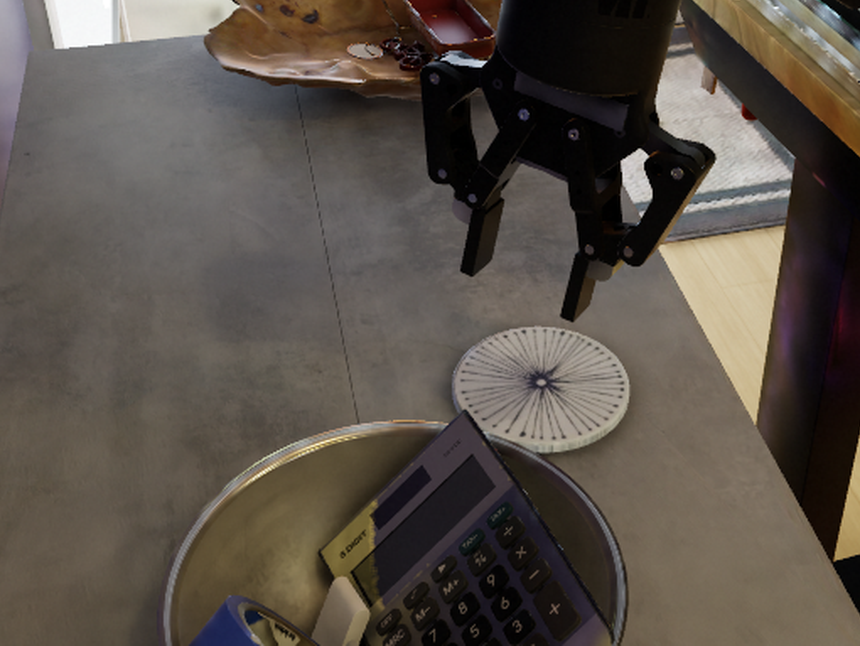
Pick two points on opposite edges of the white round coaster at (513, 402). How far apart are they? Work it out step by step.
Physical size ≈ 10.3 cm
Edges: (451, 389), (628, 389)
Apparent size = 628 - 451 = 177 px
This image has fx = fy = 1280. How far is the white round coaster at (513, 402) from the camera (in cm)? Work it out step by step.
Distance from the camera = focal length · physical size / apparent size = 1280 · 10.3 / 177 = 74.5 cm
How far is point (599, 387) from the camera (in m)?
0.749
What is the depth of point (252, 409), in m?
0.747
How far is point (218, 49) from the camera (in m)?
1.019
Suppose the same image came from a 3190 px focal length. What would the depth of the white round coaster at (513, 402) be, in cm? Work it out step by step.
Distance from the camera = focal length · physical size / apparent size = 3190 · 10.3 / 177 = 185.6 cm
